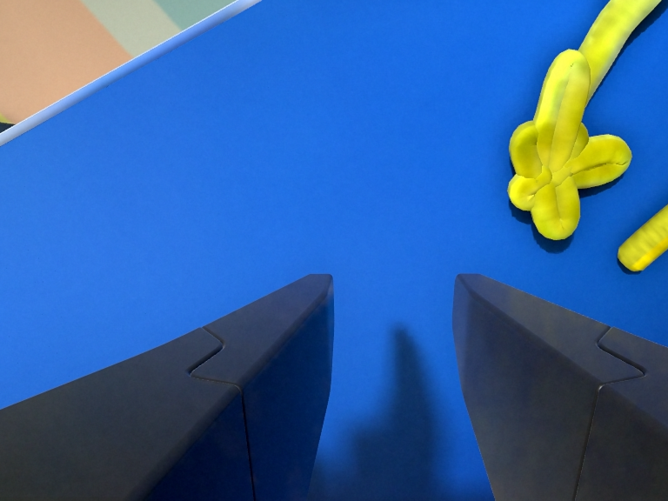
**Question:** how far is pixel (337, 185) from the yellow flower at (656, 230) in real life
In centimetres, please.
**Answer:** 8.0 cm

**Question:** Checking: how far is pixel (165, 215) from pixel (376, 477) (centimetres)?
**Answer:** 10.7 cm

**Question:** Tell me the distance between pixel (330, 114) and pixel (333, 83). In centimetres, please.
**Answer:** 0.7 cm

